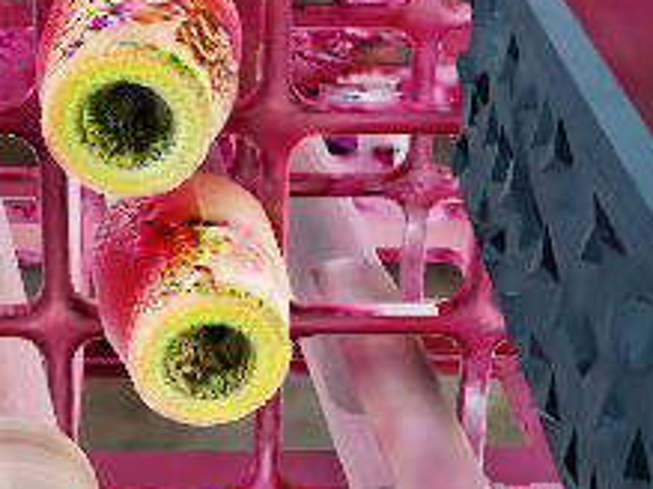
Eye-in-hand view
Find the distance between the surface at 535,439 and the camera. 16.1 centimetres
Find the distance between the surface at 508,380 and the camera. 17.2 centimetres
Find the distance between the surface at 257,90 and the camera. 12.9 centimetres
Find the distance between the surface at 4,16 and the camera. 15.5 centimetres
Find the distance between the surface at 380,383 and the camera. 14.2 centimetres
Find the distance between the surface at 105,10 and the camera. 10.9 centimetres
